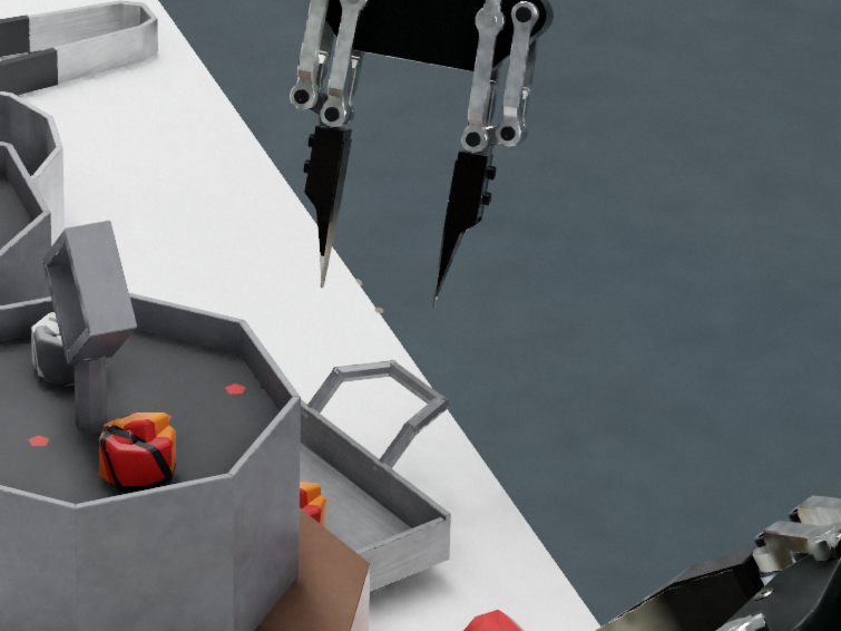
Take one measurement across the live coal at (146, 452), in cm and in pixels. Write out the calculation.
True size ≈ 2.5 cm
Edge pixels: (99, 452), (175, 452)
Size in pixels = 175 − 99 = 76 px
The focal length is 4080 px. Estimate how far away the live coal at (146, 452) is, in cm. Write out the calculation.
Depth = focal length × true size ÷ size in pixels = 4080 × 2.5 ÷ 76 = 134.2 cm
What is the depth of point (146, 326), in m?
1.443
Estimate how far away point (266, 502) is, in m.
1.377
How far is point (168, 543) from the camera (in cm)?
134.4
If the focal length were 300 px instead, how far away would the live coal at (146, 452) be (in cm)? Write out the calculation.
Depth = focal length × true size ÷ size in pixels = 300 × 2.5 ÷ 76 = 9.9 cm
